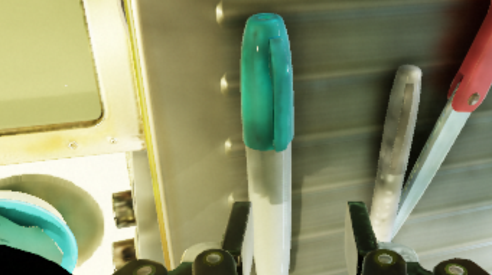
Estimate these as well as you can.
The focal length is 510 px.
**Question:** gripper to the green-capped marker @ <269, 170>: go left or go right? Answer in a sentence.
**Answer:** To grasp the green-capped marker @ <269, 170>, the jaws have to slide left.

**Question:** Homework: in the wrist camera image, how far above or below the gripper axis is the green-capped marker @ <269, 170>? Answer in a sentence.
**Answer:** On the wrist cam picture, the green-capped marker @ <269, 170> is away from where the fingers aim, vertically, by 1.2 cm up.

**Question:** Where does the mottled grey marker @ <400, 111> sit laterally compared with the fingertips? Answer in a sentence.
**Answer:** For the fingers to line up with the mottled grey marker @ <400, 111>, the hand should shift 4.5 cm right.

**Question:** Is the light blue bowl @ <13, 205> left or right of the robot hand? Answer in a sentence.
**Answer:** The light blue bowl @ <13, 205> is positioned to the gripper's left.

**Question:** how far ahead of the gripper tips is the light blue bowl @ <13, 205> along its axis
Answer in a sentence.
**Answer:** Counting only the direction the gripper points, the light blue bowl @ <13, 205> is ahead of the jaw tips by 24.7 cm.

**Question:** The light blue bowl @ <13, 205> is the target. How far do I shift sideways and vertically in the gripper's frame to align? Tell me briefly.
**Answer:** Move 25.7 cm left and 11.6 cm down.

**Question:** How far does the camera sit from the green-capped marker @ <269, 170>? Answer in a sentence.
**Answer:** Looking through the camera, the green-capped marker @ <269, 170> is about 20.8 cm away.

